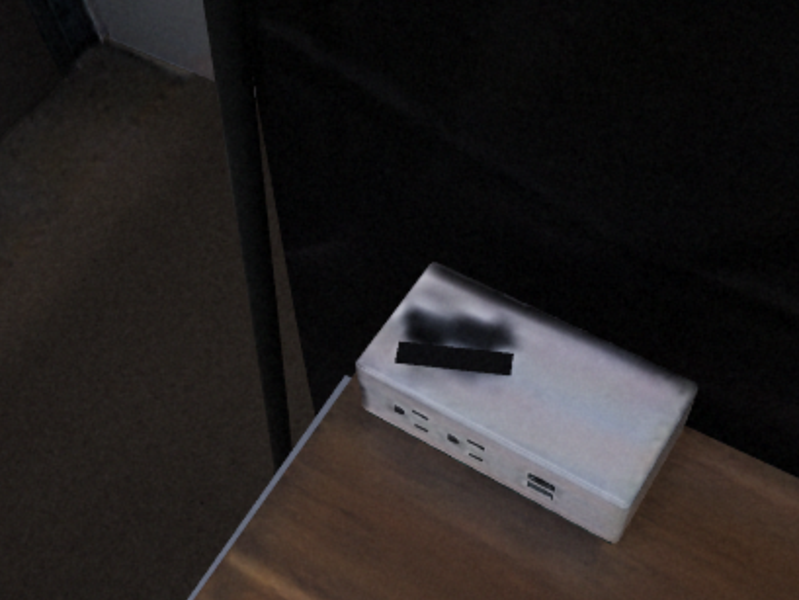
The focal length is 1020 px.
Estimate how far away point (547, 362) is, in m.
0.471
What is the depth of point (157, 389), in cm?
156.9
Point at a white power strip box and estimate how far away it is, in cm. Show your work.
Location: (585, 456)
Endpoints: (389, 320), (660, 467)
Size in pixels = √((660 - 389)² + (467 - 320)²) = 308 px
Real size ≈ 14.1 cm
Distance from the camera = focal length · real size / size in pixels = 1020 · 14.1 / 308 = 46.7 cm
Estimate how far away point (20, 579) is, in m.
1.448
